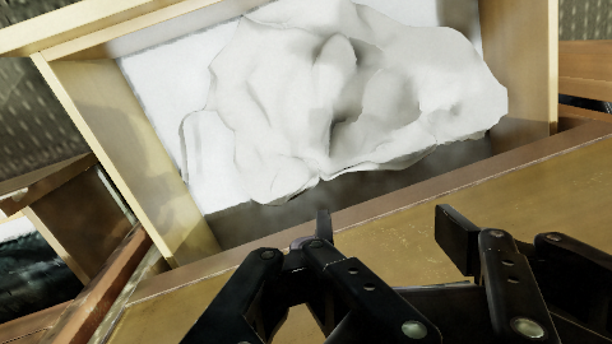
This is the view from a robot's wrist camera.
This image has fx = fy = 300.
Question: Forward distance along the gripper's axis, fingertips to the white cloth at pixel (348,71)?
Answer: 0.30 meters

Question: lateral delta fingertips to point (395,66)
Answer: 0.08 meters right

Question: Say whether I should move up or down, in my camera's view, to point at the white cloth at pixel (348,71).
Answer: up

Question: Do the fingers need to come up or go down in the wrist cam's view to aim at point (395,66)?
Answer: up

Question: Tell me the along-axis distance from the gripper's tips to point (395,66).
Answer: 0.30 meters

